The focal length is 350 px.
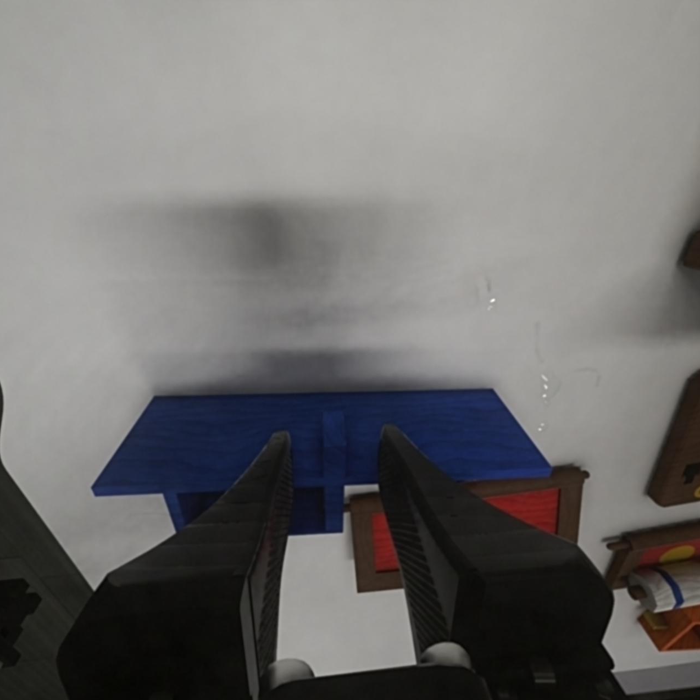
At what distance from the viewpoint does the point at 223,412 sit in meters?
0.161

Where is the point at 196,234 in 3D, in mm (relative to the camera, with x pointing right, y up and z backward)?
(-60, 46, -137)

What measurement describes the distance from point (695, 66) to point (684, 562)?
335 mm

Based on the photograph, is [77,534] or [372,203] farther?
[77,534]

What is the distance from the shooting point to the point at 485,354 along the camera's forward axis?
175mm

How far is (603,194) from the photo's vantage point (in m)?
0.142

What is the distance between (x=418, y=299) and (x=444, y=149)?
0.194 ft

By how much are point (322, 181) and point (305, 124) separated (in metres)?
0.019

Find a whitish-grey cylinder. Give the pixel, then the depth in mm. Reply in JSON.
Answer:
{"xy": [660, 588], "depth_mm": 254}

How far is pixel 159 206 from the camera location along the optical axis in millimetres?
131

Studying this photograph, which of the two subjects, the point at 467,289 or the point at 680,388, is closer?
the point at 467,289

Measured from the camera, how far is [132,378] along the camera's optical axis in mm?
166

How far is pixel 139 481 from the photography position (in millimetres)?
126

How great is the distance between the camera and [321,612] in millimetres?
285

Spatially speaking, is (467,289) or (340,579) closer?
(467,289)

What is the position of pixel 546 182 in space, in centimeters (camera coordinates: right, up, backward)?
(7.8, 6.6, -13.8)

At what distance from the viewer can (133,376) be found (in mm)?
165

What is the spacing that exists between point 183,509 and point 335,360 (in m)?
0.088
